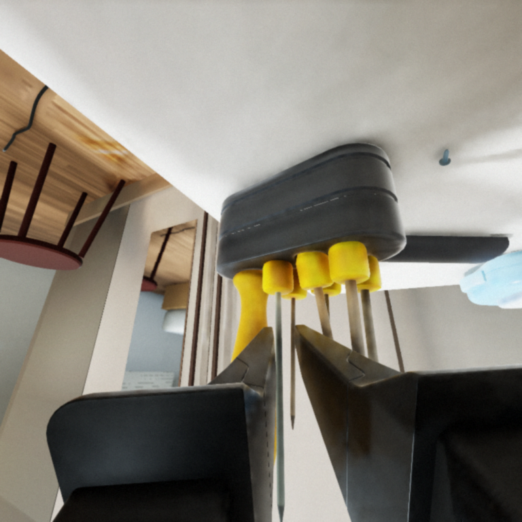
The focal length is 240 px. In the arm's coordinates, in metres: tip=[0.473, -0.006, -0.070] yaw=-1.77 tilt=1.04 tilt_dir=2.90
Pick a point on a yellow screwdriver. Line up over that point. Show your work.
Yellow screwdriver: pixel (278, 278)
Going straight down, the gripper lands at: (283, 290)
Error right in the picture ≈ -0.002 m
Error up in the picture ≈ 0.004 m
Picture right, in the arm's axes = (cos(yaw), sin(yaw)) = (cos(-1.77), sin(-1.77)) = (-0.198, -0.980)
Picture up, in the arm's axes = (-sin(yaw), cos(yaw)) = (0.980, -0.198)
Move = error right * picture right + error up * picture up = -0.002 * (-0.198, -0.980) + 0.004 * (0.980, -0.198) = (0.004, 0.001) m
Goal = tip + move = (0.473, -0.006) + (0.004, 0.001) = (0.477, -0.005) m
Length of the move = sqrt(0.004^2 + 0.001^2) = 0.004 m
Lined up already (within 0.02 m)? 0.004 < 0.02, so yes
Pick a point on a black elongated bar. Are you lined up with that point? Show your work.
Black elongated bar: pixel (478, 247)
Going straight down, the gripper lands at: (283, 290)
Error right in the picture ≈ 0.156 m
Error up in the picture ≈ -0.057 m (measured parallel to the ground, though from here the point appears above the landing spot)
Picture right, in the arm's axes = (cos(yaw), sin(yaw)) = (cos(-1.77), sin(-1.77)) = (-0.198, -0.980)
Picture up, in the arm's axes = (-sin(yaw), cos(yaw)) = (0.980, -0.198)
Move = error right * picture right + error up * picture up = 0.156 * (-0.198, -0.980) + (-0.057) * (0.980, -0.198) = (-0.087, -0.142) m
Goal = tip + move = (0.473, -0.006) + (-0.087, -0.142) = (0.386, -0.148) m
Length of the move = sqrt((-0.087)^2 + (-0.142)^2) = 0.167 m
Lined up (within 0.02 m)? 0.167 >= 0.02, so no
